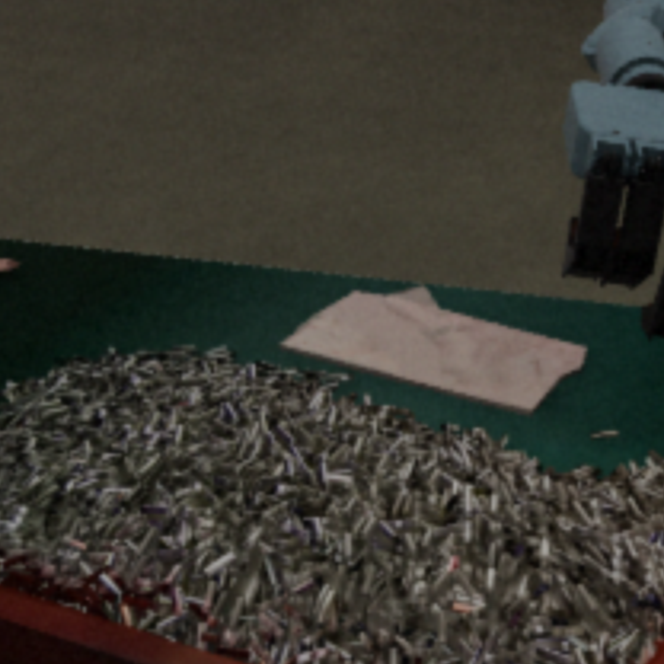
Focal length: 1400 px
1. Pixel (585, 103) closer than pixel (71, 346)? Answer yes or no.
Yes.
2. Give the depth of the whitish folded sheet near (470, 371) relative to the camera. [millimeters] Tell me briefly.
Estimated at 945 mm.
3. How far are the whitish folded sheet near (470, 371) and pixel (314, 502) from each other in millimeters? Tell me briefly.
Around 212 mm.
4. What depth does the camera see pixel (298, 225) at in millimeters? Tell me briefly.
About 2765 mm from the camera.
